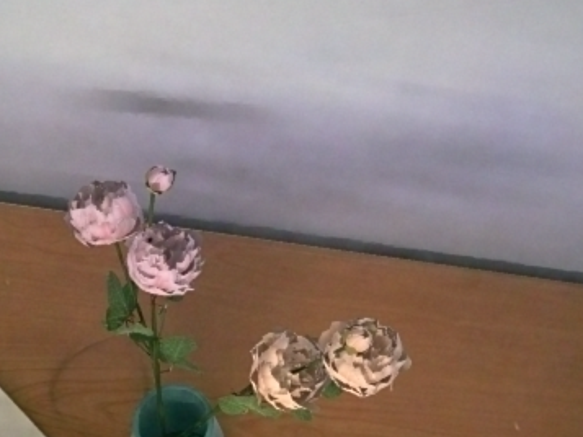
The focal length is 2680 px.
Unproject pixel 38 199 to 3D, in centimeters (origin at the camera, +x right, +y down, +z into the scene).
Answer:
(-26.3, -2.0, 278.0)

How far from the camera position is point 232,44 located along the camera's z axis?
7.358 feet

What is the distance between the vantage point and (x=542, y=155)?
7.919 ft

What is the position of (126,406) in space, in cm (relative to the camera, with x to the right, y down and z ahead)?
(-16.5, 18.9, 268.7)

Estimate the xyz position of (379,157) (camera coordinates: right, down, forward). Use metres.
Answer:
(0.081, -0.056, 2.484)

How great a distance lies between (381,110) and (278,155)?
0.20 m

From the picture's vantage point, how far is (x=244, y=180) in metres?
2.61

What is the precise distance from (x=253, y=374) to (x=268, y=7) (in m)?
0.34

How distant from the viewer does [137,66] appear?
2.33m

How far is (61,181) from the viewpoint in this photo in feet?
8.87

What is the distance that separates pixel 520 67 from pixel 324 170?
0.39 metres

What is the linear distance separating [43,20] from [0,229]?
52.4cm

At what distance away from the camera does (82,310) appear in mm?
2713

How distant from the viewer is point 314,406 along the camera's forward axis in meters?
2.29

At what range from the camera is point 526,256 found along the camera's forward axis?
8.975ft

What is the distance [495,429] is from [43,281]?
48.1 cm

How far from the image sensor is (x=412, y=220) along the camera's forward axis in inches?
105.04
